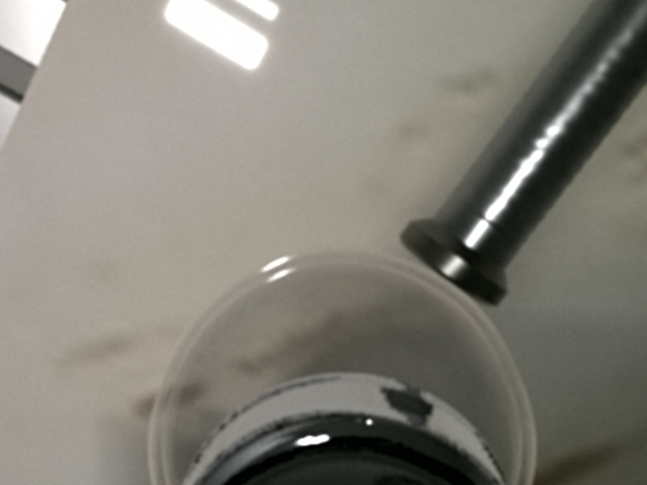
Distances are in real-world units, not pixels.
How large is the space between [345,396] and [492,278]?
57 mm

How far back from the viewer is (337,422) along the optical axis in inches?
3.67

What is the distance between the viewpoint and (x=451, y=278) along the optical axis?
0.142 metres

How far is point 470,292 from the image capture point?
143mm

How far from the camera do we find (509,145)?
0.145 metres

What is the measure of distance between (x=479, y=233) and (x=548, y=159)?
0.019 metres

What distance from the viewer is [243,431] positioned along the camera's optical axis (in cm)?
9.7

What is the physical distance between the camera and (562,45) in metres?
0.147

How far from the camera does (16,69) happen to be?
0.614 feet

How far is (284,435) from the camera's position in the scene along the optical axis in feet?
0.306

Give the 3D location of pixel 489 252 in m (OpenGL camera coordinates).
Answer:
(0.034, -0.002, -0.145)

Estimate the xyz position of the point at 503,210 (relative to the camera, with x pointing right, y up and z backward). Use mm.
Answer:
(36, 6, -144)

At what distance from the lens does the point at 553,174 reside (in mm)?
143

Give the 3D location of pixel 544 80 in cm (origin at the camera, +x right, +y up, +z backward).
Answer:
(4.4, 3.2, -14.5)
